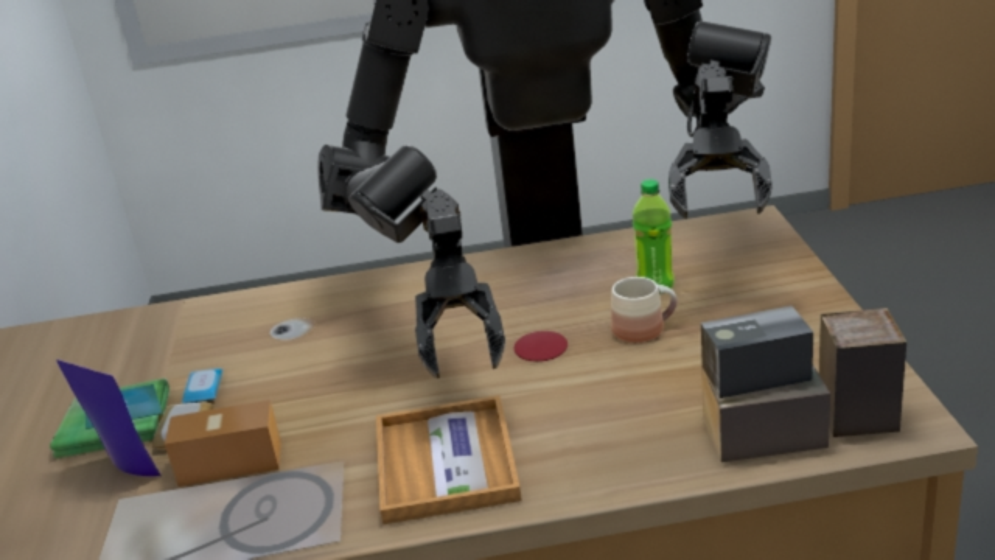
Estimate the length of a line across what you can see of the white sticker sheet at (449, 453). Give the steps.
True size ≈ 7.0 cm
Edge pixels: (432, 456), (480, 448)
Size in pixels = sqrt((480 - 432)^2 + (456 - 448)^2) = 49 px
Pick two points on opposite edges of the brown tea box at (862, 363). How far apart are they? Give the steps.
True size ≈ 17.2 cm
Edge pixels: (862, 311), (862, 435)
Size in pixels = 435 - 311 = 124 px
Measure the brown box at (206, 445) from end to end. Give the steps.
True size ≈ 15.7 cm
Edge pixels: (168, 452), (278, 433)
Size in pixels = sqrt((278 - 168)^2 + (452 - 433)^2) = 112 px
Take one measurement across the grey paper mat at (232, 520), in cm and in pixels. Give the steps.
True size ≈ 32.9 cm
Edge pixels: (104, 542), (341, 502)
Size in pixels = sqrt((341 - 104)^2 + (542 - 502)^2) = 240 px
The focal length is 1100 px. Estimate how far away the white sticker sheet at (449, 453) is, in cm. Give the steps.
Depth = focal length * true size / size in pixels = 1100 * 7.0 / 49 = 157.1 cm
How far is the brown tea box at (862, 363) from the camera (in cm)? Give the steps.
Depth = focal length * true size / size in pixels = 1100 * 17.2 / 124 = 152.6 cm
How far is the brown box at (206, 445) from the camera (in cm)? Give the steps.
Depth = focal length * true size / size in pixels = 1100 * 15.7 / 112 = 154.2 cm
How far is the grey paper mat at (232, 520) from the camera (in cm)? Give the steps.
Depth = focal length * true size / size in pixels = 1100 * 32.9 / 240 = 150.8 cm
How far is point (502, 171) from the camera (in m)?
2.151
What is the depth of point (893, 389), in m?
1.490
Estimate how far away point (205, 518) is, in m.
1.531
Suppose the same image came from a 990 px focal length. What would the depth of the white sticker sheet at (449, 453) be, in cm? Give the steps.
Depth = focal length * true size / size in pixels = 990 * 7.0 / 49 = 141.4 cm
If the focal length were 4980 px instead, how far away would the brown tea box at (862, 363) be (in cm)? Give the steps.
Depth = focal length * true size / size in pixels = 4980 * 17.2 / 124 = 690.8 cm
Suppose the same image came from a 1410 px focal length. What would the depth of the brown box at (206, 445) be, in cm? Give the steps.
Depth = focal length * true size / size in pixels = 1410 * 15.7 / 112 = 197.7 cm
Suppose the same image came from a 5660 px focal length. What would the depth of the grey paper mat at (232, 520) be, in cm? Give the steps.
Depth = focal length * true size / size in pixels = 5660 * 32.9 / 240 = 775.9 cm
